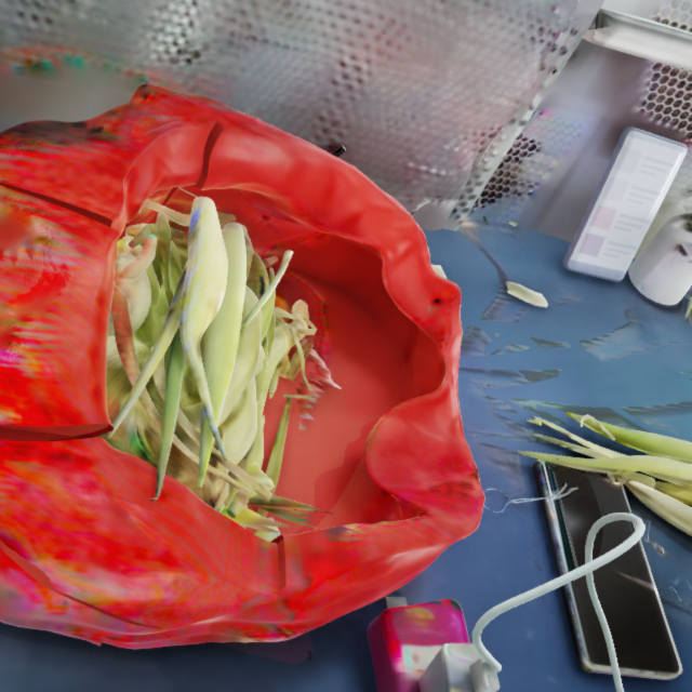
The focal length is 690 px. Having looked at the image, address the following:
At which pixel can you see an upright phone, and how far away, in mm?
(654, 171), 749 mm

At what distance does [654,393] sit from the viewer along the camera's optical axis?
70.1cm

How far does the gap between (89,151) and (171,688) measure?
340 mm

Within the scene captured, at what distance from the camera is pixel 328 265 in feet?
2.073

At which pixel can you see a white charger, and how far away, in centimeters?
(474, 657), 36.1 centimeters

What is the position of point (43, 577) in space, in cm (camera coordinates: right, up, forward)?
(-14.9, -11.4, 34.2)

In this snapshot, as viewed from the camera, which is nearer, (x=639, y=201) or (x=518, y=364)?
(x=518, y=364)

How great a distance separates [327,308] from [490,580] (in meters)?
0.267

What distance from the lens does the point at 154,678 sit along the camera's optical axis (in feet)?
1.268

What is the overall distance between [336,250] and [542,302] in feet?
0.814

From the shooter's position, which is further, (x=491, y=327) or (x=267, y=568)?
(x=491, y=327)

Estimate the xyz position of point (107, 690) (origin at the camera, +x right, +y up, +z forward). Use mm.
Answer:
(-129, -186, 375)

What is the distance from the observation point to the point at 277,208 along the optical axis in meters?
0.585

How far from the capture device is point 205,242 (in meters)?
0.467

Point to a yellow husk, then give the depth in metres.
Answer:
(208, 262), 0.457 metres

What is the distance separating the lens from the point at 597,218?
76.4cm

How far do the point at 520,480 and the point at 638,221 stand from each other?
14.66 inches

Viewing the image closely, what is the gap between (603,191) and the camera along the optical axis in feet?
2.460

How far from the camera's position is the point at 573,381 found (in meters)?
0.673

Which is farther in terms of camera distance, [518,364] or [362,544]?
[518,364]
